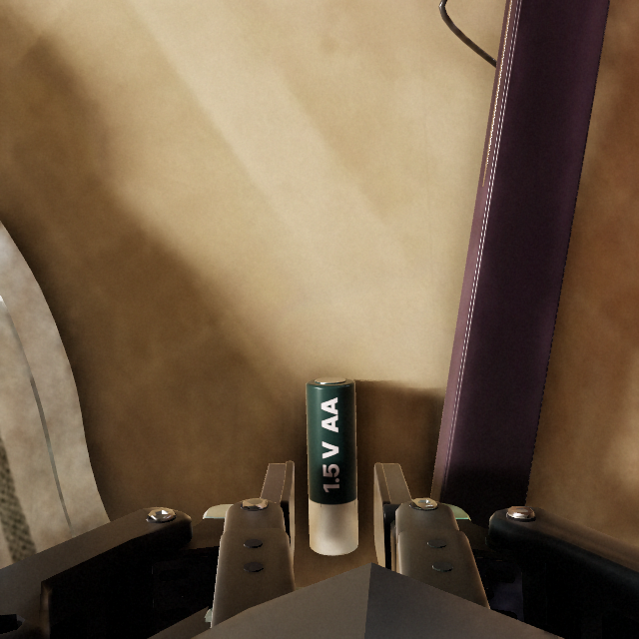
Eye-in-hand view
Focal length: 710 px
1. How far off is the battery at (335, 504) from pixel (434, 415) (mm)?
Approximately 42 millimetres
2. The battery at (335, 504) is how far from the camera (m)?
Approximately 0.198 metres
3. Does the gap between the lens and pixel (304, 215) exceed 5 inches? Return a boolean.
True
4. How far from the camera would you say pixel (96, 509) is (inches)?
Approximately 6.8 inches
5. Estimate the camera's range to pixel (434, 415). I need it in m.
Approximately 0.217 metres
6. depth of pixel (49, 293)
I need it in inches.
Approximately 7.6 inches
